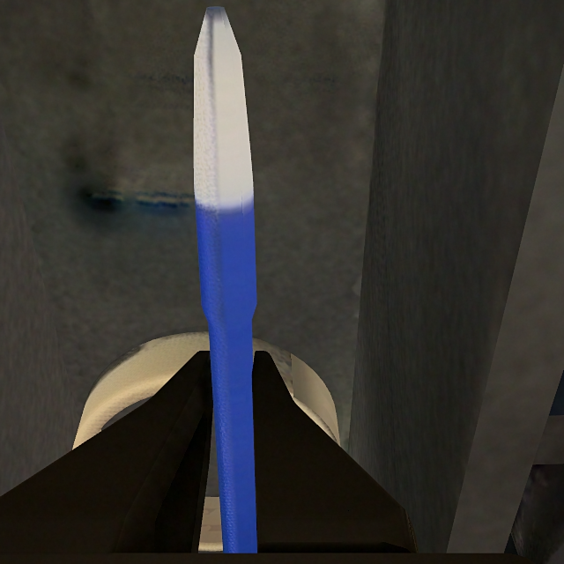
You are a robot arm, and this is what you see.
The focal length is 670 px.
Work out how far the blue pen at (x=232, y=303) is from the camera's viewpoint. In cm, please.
13.8 cm
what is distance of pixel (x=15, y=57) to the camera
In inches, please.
6.2 in
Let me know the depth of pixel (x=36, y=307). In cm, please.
19.0 cm
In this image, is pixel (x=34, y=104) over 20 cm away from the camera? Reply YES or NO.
NO
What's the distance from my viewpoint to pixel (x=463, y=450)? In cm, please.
9.7 cm
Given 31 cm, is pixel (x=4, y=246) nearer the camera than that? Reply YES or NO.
YES
